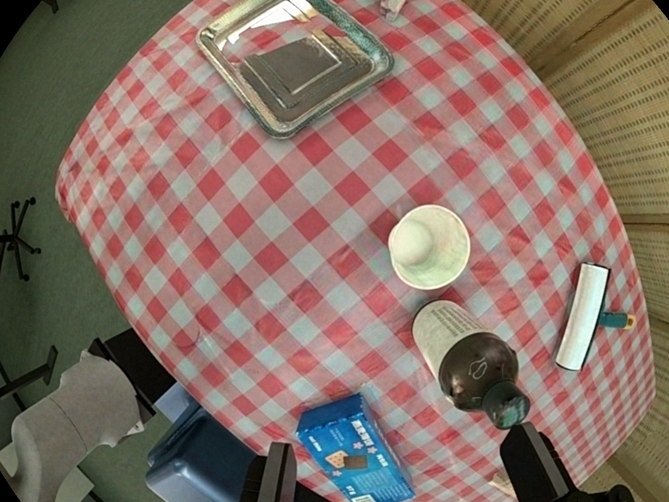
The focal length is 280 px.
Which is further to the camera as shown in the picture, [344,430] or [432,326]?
[344,430]

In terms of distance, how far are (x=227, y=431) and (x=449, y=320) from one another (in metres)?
0.552

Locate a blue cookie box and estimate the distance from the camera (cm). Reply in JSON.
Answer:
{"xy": [356, 451], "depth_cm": 28.9}

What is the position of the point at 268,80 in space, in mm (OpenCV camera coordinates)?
(-86, -216, 303)

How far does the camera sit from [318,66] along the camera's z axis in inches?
11.75

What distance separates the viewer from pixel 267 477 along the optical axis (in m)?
0.064

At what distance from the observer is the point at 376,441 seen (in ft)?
0.938

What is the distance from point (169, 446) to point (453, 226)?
677 mm

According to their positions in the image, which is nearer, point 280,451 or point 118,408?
point 280,451

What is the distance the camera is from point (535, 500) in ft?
0.160

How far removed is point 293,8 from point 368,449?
60.8 cm

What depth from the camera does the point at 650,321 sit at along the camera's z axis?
1.690 feet

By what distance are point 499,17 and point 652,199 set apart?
1.912ft

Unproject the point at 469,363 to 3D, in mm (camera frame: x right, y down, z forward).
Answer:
(94, 78, 167)

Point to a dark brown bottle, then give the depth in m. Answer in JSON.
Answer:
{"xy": [467, 352], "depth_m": 0.174}

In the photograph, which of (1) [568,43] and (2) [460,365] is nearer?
(2) [460,365]

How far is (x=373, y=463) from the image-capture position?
290mm

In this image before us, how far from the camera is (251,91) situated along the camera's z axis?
0.992 ft

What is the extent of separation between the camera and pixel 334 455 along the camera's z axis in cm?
29.1

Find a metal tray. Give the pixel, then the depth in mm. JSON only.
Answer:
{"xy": [303, 93], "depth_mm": 302}

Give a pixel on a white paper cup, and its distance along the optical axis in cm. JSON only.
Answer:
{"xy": [436, 229], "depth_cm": 28.9}
